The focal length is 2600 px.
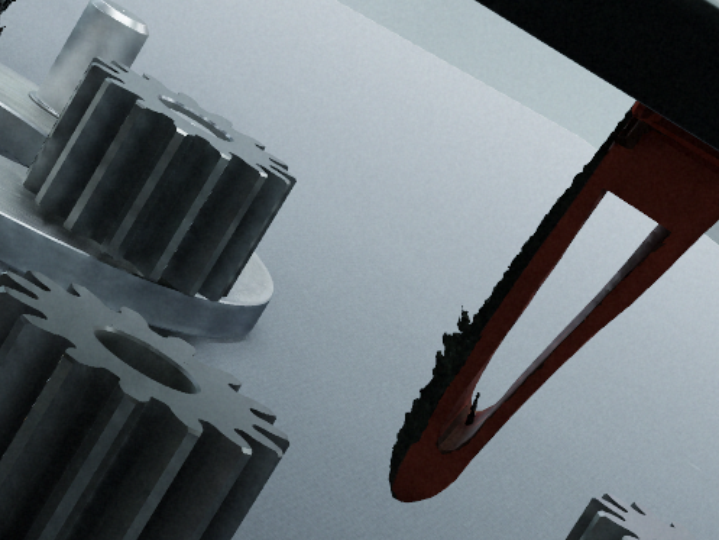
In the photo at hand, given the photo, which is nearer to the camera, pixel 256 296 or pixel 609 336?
pixel 256 296

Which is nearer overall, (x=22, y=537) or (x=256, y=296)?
(x=22, y=537)

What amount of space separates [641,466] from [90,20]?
16.9cm

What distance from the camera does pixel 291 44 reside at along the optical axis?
1.021 metres

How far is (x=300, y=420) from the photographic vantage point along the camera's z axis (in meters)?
0.458

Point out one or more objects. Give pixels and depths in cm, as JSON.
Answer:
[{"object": "planetary gear", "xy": [52, 368], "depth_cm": 31.3}]

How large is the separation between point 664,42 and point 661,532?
0.179 meters

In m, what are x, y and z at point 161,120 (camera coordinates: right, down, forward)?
(-0.034, -0.026, 0.447)

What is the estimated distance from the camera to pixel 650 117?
10.64 inches

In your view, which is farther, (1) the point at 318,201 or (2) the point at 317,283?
(1) the point at 318,201

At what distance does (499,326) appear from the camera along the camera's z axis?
0.294 meters

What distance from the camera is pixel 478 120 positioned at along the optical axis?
116.8 centimetres

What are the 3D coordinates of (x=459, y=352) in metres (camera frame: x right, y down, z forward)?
(0.011, 0.009, 0.298)

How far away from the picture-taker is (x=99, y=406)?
310 mm

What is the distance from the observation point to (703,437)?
0.699 metres

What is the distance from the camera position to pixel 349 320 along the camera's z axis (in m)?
0.569

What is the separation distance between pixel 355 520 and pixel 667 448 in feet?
0.810

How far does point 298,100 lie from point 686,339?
15.2 cm
